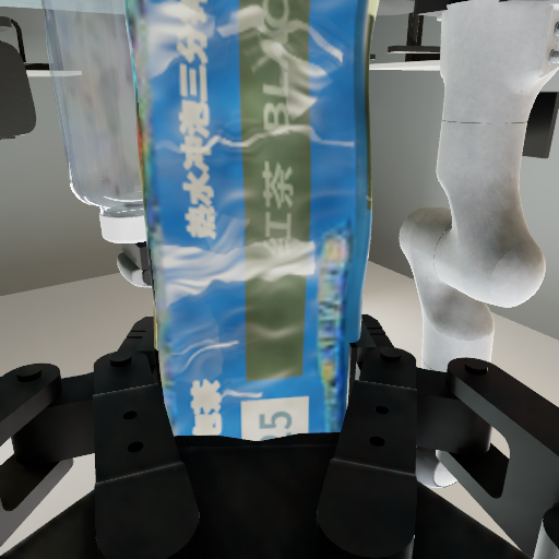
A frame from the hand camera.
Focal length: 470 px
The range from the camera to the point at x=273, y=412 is 5.0 inches.
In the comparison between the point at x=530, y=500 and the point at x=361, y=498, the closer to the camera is the point at x=361, y=498.
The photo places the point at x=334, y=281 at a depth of 4.6 inches.
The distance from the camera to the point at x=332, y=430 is 5.1 inches.
